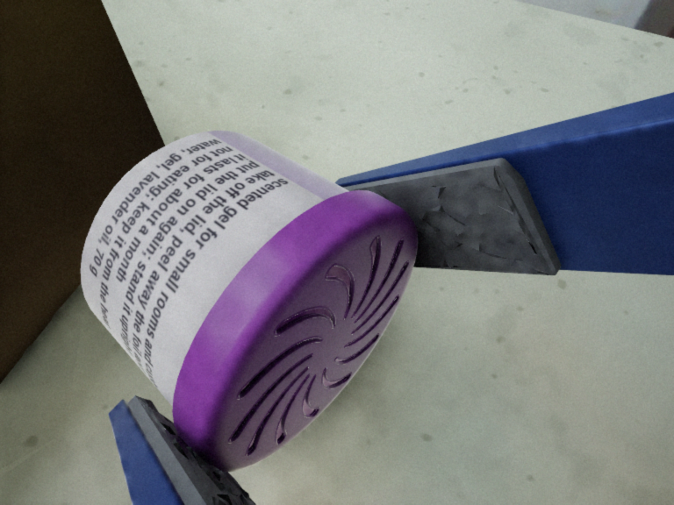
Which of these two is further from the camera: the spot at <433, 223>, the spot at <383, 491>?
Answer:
spot at <383, 491>
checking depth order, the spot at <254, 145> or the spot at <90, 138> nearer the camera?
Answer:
spot at <254, 145>
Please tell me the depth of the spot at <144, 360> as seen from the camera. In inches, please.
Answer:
3.2
